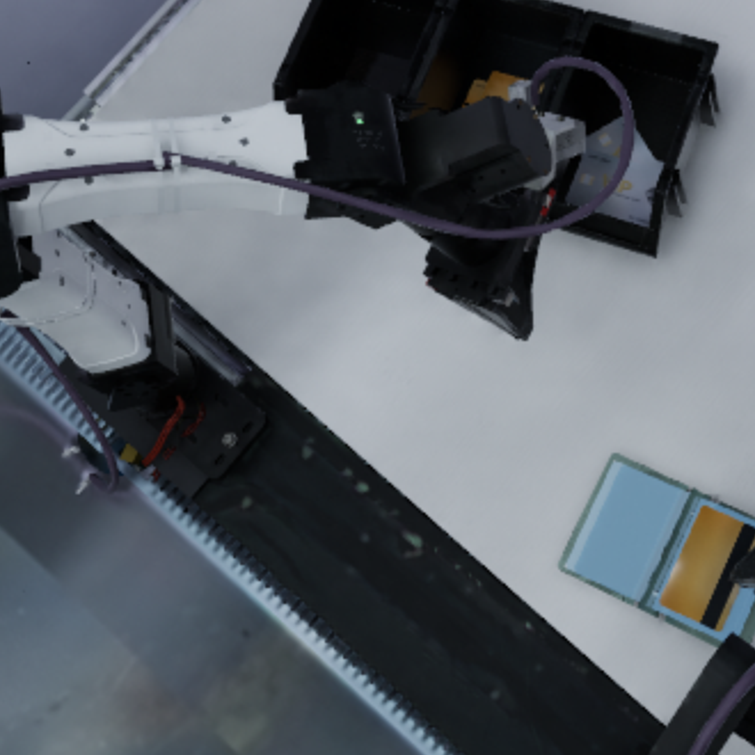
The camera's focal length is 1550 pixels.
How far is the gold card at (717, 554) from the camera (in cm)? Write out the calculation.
True span ≈ 8.5 cm
Edge pixels: (689, 617), (734, 517)
Span in the image = √((734 - 689)² + (617 - 517)²) = 110 px
Distance = focal length · true span / span in the image = 1550 · 8.5 / 110 = 119.8 cm
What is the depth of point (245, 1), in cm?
147.2
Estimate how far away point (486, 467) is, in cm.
128.5
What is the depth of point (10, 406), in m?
1.36
